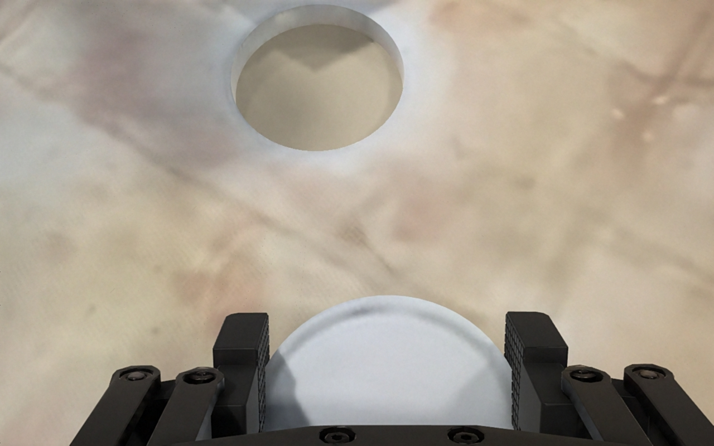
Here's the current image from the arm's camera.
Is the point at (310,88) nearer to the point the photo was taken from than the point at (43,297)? No
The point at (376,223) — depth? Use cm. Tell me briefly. Roughly 23.2 cm from the viewpoint.
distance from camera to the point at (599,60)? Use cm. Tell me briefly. Looks like 25.2 cm.
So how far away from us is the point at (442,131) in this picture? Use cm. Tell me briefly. Close to 24.3 cm.
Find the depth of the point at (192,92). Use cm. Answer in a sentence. I'd say 25.0 cm.
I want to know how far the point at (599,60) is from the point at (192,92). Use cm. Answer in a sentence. My estimate is 12.1 cm.
